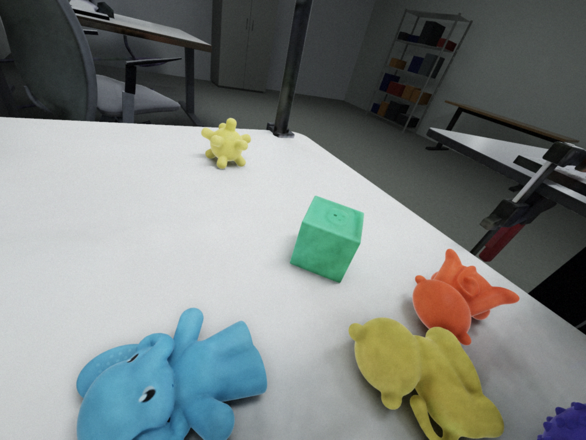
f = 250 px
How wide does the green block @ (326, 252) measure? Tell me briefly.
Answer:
5.3cm wide.
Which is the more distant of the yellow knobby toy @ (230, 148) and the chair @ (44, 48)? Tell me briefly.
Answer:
My answer is the chair.
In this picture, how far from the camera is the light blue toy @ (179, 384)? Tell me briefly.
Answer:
Estimated at 12.7cm.
